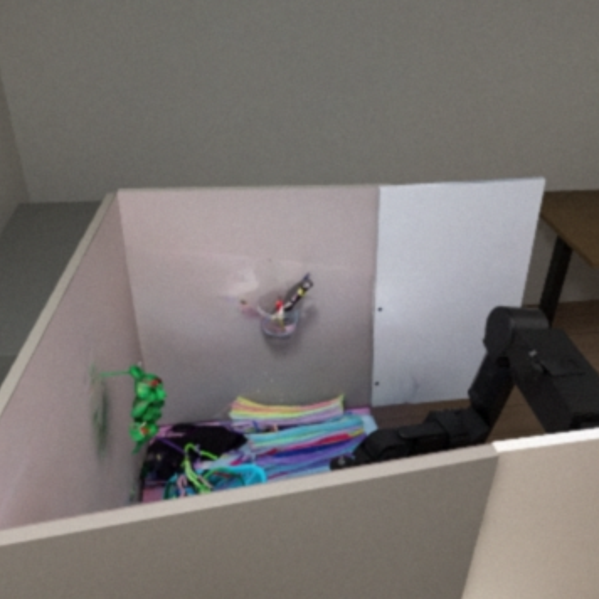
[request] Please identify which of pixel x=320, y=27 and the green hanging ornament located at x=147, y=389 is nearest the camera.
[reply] green hanging ornament located at x=147, y=389
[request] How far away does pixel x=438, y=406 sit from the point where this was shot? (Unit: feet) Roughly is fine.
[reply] 9
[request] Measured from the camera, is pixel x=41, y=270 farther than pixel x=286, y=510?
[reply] Yes
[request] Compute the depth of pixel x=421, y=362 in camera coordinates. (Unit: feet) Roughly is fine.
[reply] 6
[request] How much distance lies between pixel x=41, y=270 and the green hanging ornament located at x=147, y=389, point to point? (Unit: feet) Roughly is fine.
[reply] 4
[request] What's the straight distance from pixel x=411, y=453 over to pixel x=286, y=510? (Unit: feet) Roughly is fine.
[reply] 3
